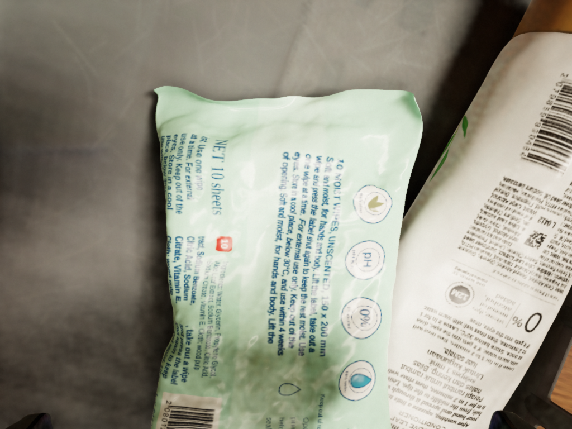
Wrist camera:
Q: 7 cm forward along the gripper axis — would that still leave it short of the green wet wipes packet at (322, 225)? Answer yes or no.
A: No
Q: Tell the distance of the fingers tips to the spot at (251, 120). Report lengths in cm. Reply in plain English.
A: From the fingertips, the distance to the spot at (251, 120) comes to 8.7 cm.
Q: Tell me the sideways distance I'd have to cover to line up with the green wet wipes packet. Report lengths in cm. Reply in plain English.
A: The left/right gap between the gripper fingers and the green wet wipes packet measures 1.6 cm to the right.
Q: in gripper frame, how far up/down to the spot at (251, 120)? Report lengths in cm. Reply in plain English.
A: The TCP, moving up or down in the gripper frame to center on the spot at (251, 120), needs to go 5.6 cm up.
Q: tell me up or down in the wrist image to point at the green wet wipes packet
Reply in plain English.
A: In image space, the end effector points at the green wet wipes packet after moving up.
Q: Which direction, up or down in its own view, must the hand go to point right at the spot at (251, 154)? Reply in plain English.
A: To face the spot at (251, 154) head-on, the arm should shift in its camera frame up.
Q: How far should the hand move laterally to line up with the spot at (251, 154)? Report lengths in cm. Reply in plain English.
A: The TCP must translate sideways to align with the spot at (251, 154), by 0.5 cm to the left.
